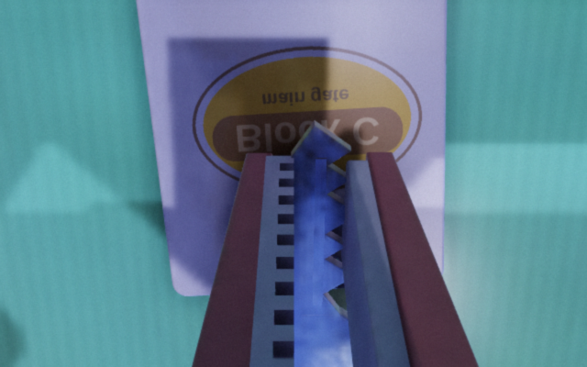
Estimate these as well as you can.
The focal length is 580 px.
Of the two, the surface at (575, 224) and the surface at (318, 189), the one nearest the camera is the surface at (318, 189).
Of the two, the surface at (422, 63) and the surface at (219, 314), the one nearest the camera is the surface at (219, 314).
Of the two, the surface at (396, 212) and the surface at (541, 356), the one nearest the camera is the surface at (396, 212).
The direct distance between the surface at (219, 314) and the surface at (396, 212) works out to 2.6 centimeters.
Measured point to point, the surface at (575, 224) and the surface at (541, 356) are 3.0 centimeters apart.
